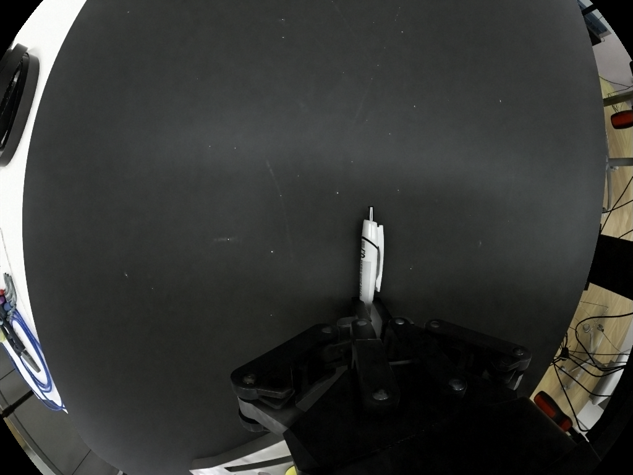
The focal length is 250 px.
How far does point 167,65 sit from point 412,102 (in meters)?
0.186

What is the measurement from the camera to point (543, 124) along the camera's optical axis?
0.144 metres

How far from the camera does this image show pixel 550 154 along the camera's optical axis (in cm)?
14.8

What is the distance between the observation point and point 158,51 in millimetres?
133

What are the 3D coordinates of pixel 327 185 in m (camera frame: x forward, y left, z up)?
(0.153, -0.007, 0.032)

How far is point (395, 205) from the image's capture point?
0.156 meters

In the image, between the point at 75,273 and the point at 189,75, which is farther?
the point at 75,273

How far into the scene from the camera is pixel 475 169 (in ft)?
0.498

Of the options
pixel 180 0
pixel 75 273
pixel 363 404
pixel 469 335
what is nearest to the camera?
pixel 363 404

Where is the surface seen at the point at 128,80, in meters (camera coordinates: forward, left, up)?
(0.136, 0.156, 0.131)

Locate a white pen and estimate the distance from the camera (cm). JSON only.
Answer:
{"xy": [374, 265], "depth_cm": 15.1}

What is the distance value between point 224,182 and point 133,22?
201 mm

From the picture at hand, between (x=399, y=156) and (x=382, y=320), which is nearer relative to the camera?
(x=382, y=320)

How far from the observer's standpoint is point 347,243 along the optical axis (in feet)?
0.523

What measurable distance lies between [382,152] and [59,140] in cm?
30.4

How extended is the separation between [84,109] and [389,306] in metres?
0.316

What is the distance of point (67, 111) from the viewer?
0.446 feet

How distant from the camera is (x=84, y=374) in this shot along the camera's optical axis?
0.602 ft
